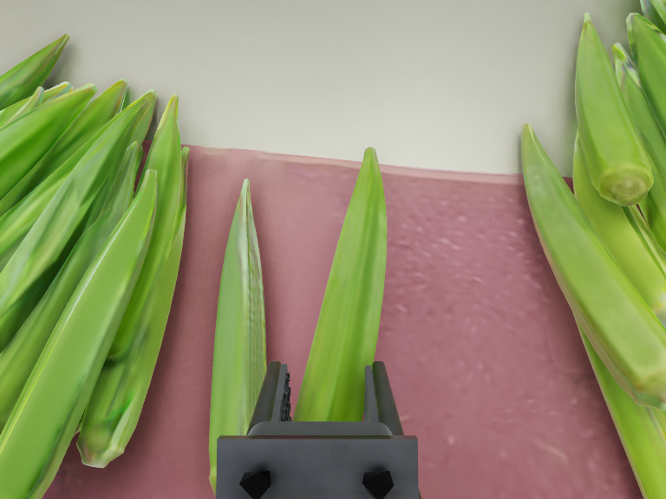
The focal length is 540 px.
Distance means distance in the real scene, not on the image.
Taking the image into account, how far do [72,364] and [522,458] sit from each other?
0.178 meters

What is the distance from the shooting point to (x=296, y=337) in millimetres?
248

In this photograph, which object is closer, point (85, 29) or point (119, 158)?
point (119, 158)

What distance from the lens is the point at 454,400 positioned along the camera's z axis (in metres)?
0.232

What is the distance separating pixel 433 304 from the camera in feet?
0.821

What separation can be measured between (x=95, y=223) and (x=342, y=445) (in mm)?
190

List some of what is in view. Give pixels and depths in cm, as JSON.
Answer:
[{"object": "green okra pod", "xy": [361, 232], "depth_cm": 20.9}]

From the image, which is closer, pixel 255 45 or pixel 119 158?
pixel 119 158

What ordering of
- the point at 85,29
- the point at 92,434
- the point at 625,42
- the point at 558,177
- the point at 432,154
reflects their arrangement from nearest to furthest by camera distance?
the point at 92,434 < the point at 558,177 < the point at 432,154 < the point at 625,42 < the point at 85,29

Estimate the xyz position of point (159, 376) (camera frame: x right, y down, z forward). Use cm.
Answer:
(-7.9, 5.8, 24.5)

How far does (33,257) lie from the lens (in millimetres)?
213

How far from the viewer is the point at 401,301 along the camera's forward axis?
0.252 metres

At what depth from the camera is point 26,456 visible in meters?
0.179

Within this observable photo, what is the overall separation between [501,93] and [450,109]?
0.100 ft

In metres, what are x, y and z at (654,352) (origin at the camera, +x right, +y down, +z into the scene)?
(0.109, 0.035, 0.184)

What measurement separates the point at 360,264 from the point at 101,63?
0.232 meters

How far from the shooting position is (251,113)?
0.307 m

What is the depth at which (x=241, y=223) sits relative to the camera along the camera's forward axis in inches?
10.16
